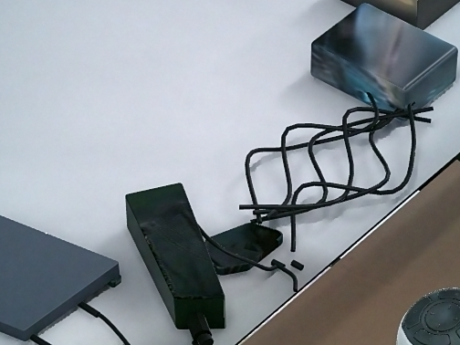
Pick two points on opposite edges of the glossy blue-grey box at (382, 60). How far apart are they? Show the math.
True size ≈ 17.6 cm
Edges: (323, 32), (443, 90)
Apparent size = √((443 - 323)² + (90 - 32)²) = 133 px
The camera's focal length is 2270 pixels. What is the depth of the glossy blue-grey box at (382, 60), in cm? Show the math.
Distance from the camera = focal length × true size / apparent size = 2270 × 17.6 / 133 = 300.4 cm
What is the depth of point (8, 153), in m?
2.916
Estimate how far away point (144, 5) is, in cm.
315.5
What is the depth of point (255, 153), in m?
2.912
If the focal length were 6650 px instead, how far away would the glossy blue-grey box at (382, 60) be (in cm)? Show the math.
Distance from the camera = focal length × true size / apparent size = 6650 × 17.6 / 133 = 880.0 cm
